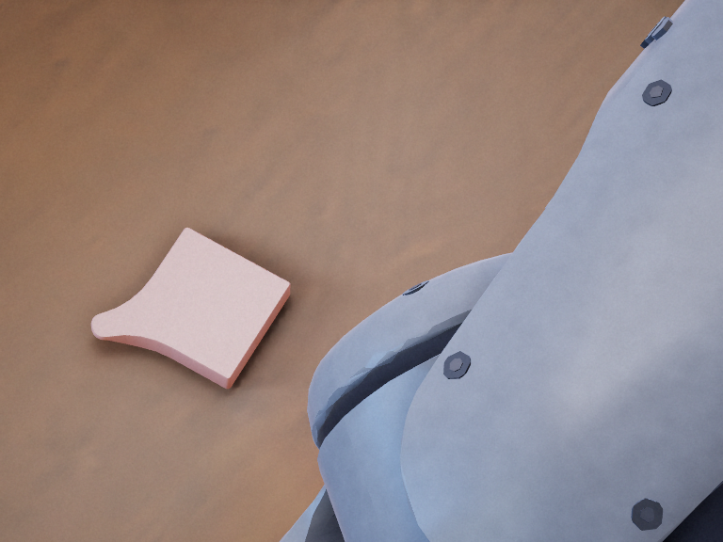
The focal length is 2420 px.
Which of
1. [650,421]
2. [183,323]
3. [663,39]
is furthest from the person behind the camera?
[183,323]

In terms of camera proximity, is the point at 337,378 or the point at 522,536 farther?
the point at 337,378

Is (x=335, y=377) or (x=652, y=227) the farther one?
(x=335, y=377)

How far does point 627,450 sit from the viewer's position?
406 mm

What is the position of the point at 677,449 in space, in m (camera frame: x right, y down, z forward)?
(0.053, 0.030, 0.406)

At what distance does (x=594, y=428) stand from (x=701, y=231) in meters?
0.040

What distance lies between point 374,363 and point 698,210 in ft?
0.224

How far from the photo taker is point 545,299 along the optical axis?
1.376 feet

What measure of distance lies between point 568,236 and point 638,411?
0.117ft

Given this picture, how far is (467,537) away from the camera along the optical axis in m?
0.411

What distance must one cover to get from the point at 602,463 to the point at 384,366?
0.055 meters

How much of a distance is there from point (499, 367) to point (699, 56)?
2.66 inches

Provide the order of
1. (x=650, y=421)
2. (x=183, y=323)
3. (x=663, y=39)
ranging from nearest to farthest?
(x=650, y=421)
(x=663, y=39)
(x=183, y=323)

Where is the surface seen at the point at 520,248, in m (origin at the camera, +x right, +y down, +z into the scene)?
(0.028, -0.004, 0.428)

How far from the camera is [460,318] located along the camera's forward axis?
0.440 meters

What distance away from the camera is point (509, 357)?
16.40 inches

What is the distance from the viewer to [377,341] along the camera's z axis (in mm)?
446

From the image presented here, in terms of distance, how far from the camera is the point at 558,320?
1.367ft

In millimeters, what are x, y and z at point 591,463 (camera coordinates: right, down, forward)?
(39, 32, 406)

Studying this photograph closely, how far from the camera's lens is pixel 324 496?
503mm

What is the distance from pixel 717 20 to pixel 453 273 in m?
0.067

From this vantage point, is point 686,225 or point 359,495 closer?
point 686,225

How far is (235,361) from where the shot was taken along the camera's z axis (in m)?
0.801
